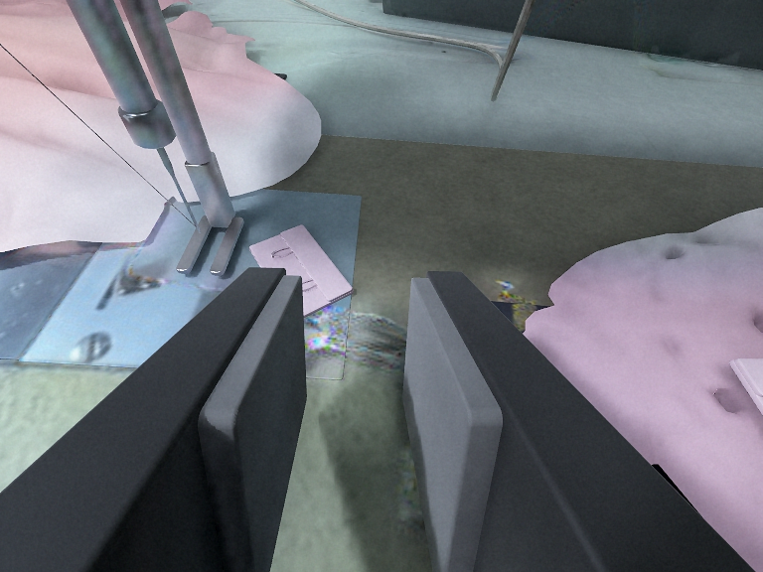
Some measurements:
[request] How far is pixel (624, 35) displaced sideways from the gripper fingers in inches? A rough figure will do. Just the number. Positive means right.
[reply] 8
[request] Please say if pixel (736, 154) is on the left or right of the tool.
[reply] right
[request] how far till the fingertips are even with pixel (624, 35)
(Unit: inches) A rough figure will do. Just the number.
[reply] 9
